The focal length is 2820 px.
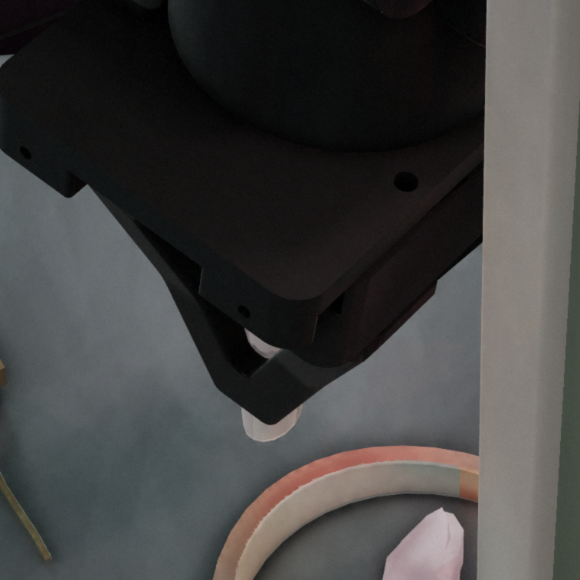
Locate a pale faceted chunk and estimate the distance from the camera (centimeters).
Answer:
(412, 578), 57.6 centimeters

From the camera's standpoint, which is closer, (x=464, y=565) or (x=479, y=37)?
(x=479, y=37)

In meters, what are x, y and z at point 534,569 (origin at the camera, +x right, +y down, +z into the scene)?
(0.026, 0.029, 0.295)

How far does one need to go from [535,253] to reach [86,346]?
368 millimetres

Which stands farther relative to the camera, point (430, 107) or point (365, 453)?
point (365, 453)

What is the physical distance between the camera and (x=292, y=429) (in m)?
0.610

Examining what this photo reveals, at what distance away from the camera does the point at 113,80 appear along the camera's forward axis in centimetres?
44.4

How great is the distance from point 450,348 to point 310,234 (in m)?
0.199

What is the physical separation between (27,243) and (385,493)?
111mm

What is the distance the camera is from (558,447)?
0.906 feet

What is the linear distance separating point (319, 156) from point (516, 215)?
0.164m

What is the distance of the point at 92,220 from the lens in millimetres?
654

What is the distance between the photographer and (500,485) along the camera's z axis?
12.43 inches

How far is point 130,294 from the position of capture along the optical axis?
0.638 m

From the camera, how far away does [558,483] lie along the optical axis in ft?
0.918

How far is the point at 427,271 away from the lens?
45.9 centimetres

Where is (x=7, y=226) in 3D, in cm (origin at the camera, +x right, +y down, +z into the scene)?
(-6.6, -1.5, 65.3)

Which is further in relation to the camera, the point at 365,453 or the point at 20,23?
the point at 20,23

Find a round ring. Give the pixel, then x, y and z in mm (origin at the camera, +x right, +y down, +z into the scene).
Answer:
(384, 471), at (20, 38, 590)
